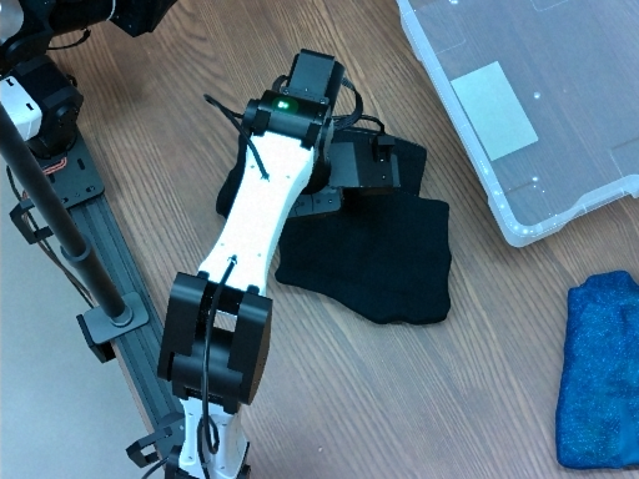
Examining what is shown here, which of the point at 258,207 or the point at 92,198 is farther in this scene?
the point at 92,198

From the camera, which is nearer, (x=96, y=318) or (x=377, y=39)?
(x=96, y=318)

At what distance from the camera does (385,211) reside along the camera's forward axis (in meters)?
1.712

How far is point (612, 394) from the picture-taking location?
169.6cm

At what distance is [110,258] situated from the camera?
1766 mm

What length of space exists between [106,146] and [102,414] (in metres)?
0.800

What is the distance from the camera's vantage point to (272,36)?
6.127 ft

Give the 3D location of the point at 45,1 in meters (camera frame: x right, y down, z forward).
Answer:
(-0.284, -0.246, 1.478)

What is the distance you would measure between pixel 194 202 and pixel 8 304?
0.863 m

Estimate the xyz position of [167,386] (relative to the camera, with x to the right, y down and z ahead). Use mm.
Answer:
(-183, 177, 1721)

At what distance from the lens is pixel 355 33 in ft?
6.128

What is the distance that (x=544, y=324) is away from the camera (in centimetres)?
175.7

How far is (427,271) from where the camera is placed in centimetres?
174.1

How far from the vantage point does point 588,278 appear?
5.764 feet

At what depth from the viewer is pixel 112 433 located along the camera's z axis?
97.92 inches

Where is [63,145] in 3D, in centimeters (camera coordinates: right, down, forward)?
(-31.7, -11.6, 176.2)

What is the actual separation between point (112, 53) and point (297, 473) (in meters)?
0.598

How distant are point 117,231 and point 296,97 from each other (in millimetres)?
448

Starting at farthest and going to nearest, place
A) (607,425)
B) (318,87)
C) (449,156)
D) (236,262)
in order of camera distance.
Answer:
(449,156) → (607,425) → (318,87) → (236,262)

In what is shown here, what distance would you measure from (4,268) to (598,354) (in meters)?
1.250

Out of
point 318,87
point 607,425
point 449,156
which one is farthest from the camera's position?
point 449,156

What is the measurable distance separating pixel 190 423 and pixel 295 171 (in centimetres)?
27.4

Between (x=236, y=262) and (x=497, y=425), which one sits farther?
(x=497, y=425)
